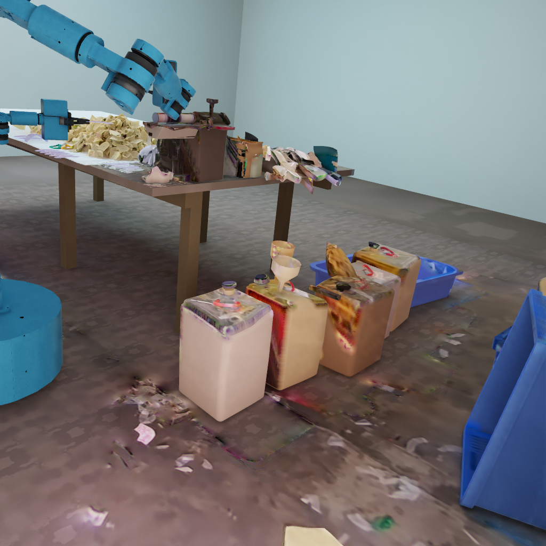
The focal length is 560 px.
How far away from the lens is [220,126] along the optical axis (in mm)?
2145

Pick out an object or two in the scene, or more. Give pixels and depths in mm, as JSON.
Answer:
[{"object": "machine", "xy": [202, 136], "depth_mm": 2138}, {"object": "whitish plastic container", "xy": [214, 318], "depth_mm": 1814}]

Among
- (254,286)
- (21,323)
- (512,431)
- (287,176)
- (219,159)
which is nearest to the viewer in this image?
(512,431)

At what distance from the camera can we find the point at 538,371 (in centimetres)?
142.0

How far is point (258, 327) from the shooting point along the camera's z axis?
6.140 ft

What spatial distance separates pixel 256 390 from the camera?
1984 millimetres

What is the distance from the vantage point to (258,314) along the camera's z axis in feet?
6.165

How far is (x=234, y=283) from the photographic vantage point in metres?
1.981

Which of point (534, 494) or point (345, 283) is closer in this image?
point (534, 494)

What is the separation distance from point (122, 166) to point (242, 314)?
0.897 metres

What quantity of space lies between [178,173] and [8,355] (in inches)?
36.78

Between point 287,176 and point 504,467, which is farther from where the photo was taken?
point 287,176

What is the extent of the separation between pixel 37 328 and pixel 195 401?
1.908ft

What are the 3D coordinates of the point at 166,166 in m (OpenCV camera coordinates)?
(-0.440, -0.438, 2.284)

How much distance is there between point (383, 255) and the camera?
270.1cm

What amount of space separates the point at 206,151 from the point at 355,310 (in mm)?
851

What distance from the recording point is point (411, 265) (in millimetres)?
2672

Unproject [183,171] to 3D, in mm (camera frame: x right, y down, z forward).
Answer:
(-357, -402, 2209)
